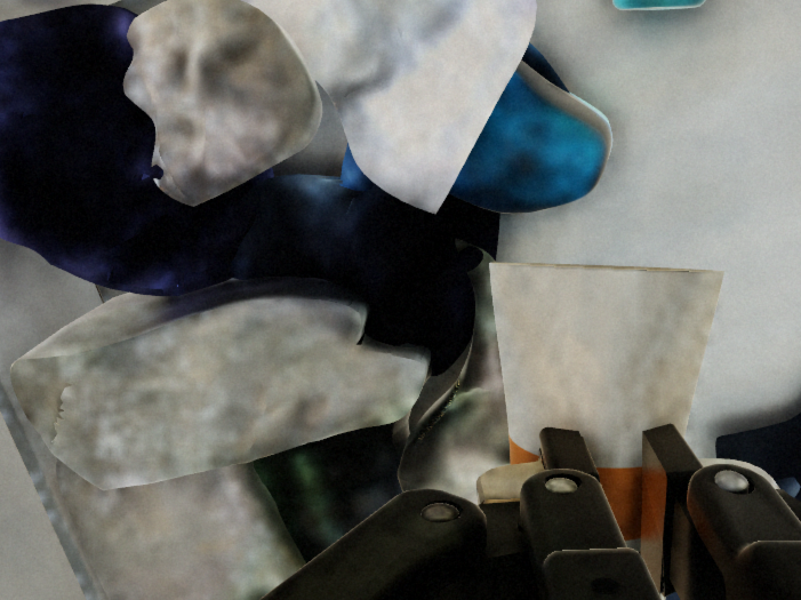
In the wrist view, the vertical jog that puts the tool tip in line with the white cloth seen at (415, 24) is 7.7 cm up.
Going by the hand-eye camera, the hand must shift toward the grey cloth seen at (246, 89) up.
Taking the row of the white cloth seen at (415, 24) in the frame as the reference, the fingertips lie below it.
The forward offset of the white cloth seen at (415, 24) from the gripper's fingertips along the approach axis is 8.1 cm.
